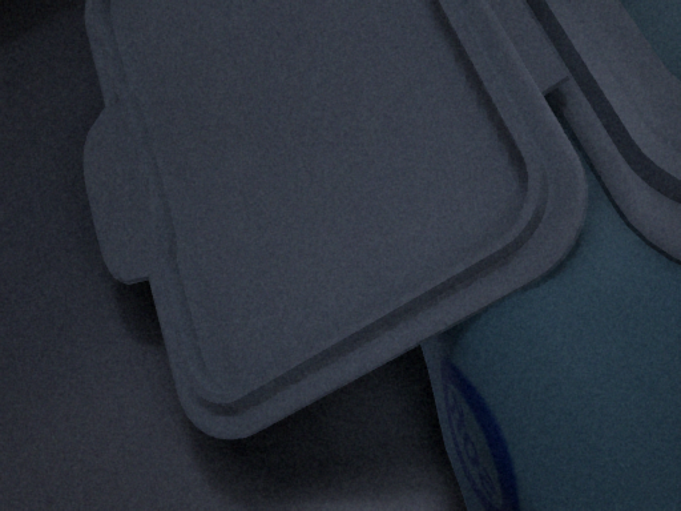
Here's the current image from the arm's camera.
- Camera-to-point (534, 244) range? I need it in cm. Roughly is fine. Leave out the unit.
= 8
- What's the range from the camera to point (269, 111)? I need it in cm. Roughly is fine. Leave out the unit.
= 11
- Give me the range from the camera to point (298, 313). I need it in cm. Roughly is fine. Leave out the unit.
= 10
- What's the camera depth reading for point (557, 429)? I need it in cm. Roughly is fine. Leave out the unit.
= 8
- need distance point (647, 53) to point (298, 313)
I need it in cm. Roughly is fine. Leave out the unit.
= 6
